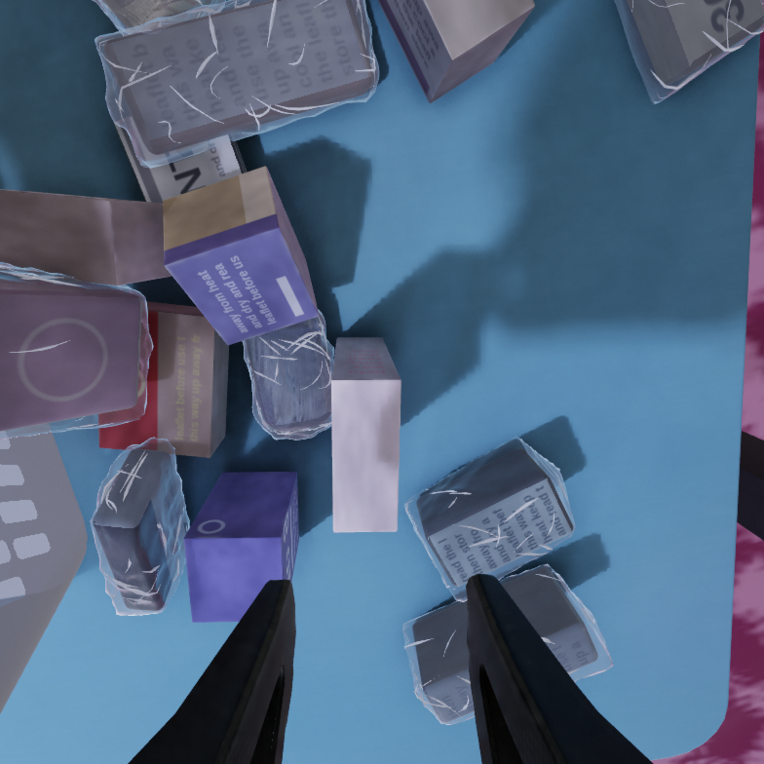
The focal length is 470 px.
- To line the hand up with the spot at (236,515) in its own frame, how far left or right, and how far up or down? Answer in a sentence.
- You'd move 51 millimeters left and 40 millimeters down.
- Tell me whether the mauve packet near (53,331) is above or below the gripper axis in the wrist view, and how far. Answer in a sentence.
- I'd say 36 millimeters up.
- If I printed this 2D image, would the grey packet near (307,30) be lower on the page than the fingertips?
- No.
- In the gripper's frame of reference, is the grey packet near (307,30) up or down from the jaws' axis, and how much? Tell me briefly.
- Approximately 113 millimeters up.
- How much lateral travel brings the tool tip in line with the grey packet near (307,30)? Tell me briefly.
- Roughly 22 millimeters left.
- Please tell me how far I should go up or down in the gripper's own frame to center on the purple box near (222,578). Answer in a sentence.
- Go 52 millimeters down.
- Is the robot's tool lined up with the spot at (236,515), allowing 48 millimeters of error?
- no
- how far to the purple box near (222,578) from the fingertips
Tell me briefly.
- Looks like 88 millimeters.
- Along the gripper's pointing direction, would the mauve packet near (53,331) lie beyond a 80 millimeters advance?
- no
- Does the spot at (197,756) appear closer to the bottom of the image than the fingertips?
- Yes.
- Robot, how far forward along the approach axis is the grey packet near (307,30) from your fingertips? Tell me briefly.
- Around 121 millimeters to go.
